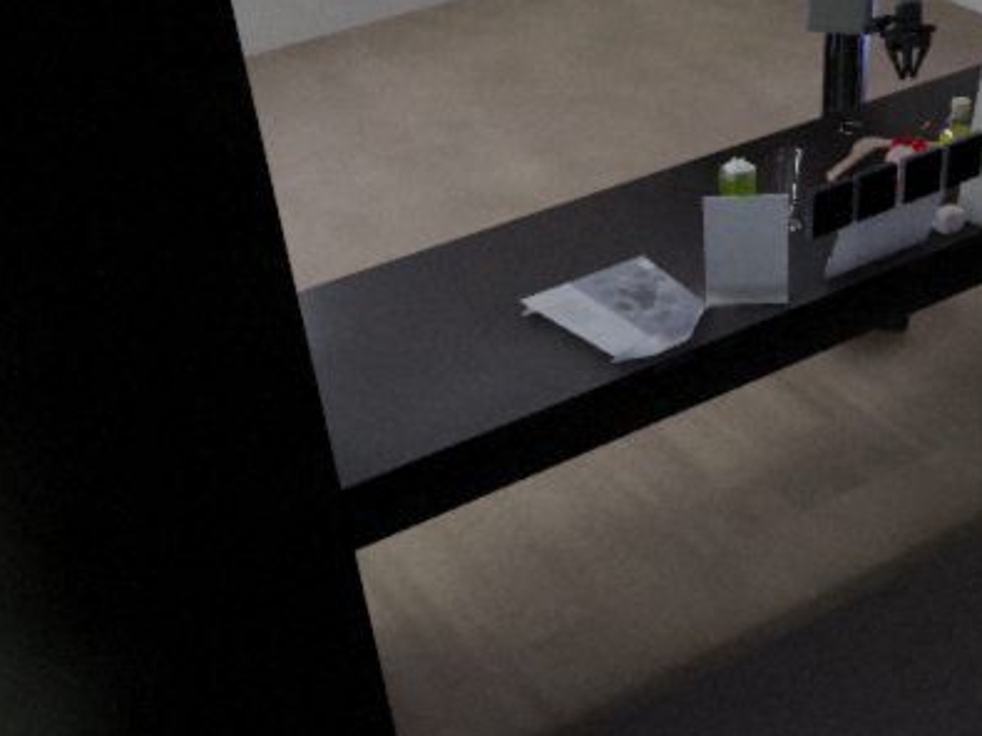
### How wide is the menu stand at [752, 242], in m?
0.14

### Range to the grey magazine, in m?
2.60

